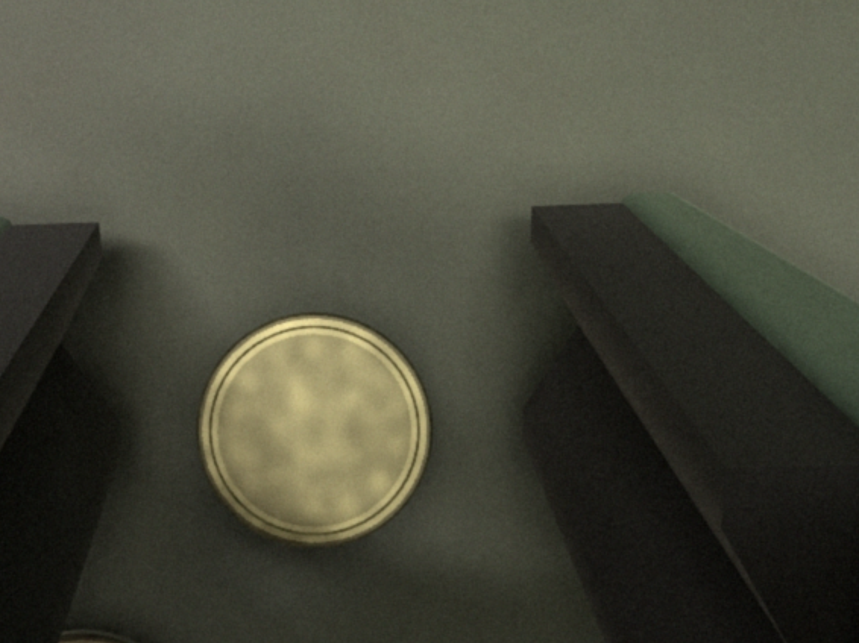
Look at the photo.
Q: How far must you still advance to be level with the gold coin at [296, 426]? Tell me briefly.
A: 5 mm forward.
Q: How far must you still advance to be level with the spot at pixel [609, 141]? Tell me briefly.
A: 16 mm forward.
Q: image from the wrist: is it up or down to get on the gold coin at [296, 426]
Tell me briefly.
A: Go down to aim at the gold coin at [296, 426].
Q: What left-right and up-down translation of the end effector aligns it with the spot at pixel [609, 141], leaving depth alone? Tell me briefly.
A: Shift it 28 mm to the right and 14 mm up.
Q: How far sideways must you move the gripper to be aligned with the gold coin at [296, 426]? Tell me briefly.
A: From here, 2 mm to the left.
